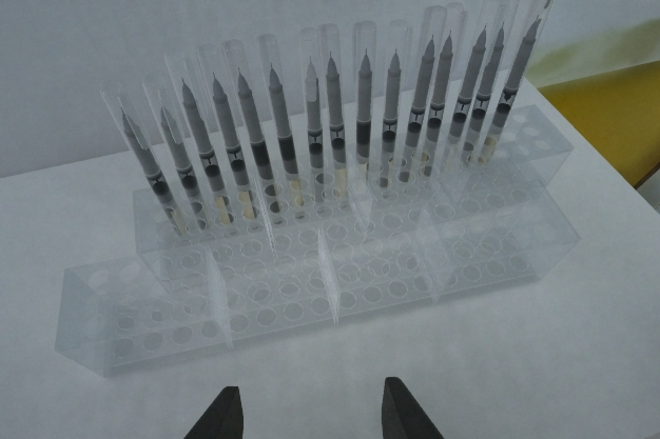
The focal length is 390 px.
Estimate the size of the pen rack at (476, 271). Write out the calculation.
True size ~ 30.0 cm
Opposite edges: (56, 328), (575, 230)
Apparent size = sqrt((575 - 56)**2 + (328 - 230)**2) = 528 px
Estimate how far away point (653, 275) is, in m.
0.286
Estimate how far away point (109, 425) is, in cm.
23.3
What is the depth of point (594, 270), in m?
0.288
